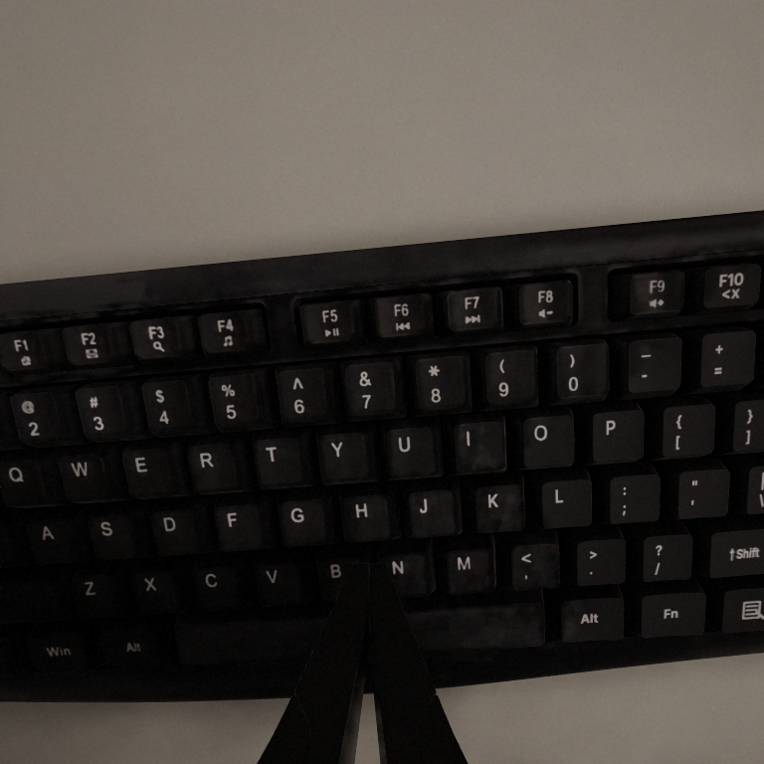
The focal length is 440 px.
* **TCP approach offset of the surface at <153, 22>:** 10.0cm
* **TCP approach offset of the surface at <309, 515>:** 1.7cm
* **TCP approach offset of the surface at <748, 141>:** 8.1cm
* **the surface at <748, 141> left-right offset from the fingertips:** Right 11.5cm
* **gripper lateral delta to the surface at <153, 22>:** Left 6.6cm
